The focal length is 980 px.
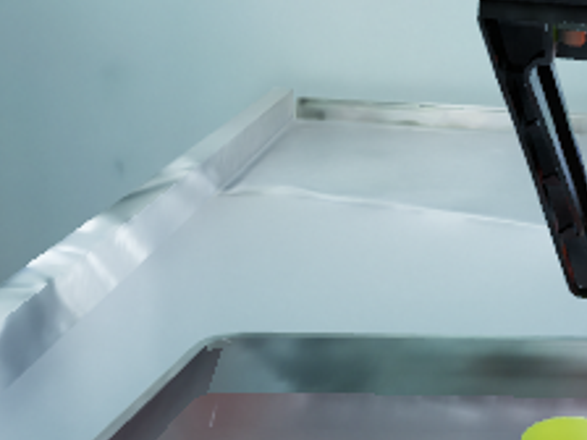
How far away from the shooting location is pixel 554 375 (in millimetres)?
291

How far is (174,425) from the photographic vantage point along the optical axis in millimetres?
288

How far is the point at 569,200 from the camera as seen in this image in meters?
0.223

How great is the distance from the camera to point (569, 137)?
0.254 m

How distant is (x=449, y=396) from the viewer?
0.295m

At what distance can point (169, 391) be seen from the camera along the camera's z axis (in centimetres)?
27.6

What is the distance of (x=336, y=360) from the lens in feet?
0.982
